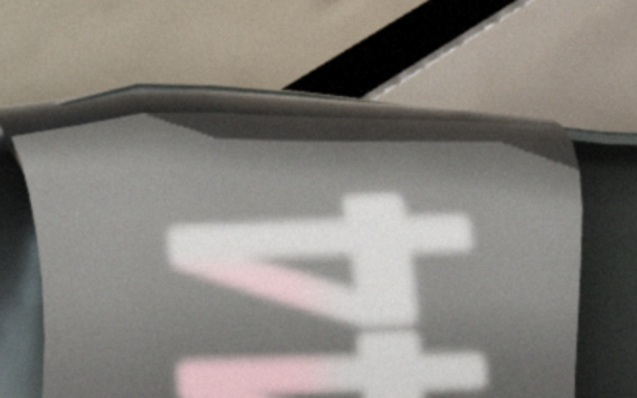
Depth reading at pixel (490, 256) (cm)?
around 15.2 cm
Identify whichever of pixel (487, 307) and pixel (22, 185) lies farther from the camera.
pixel (22, 185)
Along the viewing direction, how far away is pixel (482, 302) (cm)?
around 15.1 cm
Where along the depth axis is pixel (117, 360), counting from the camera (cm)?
around 15.6 cm
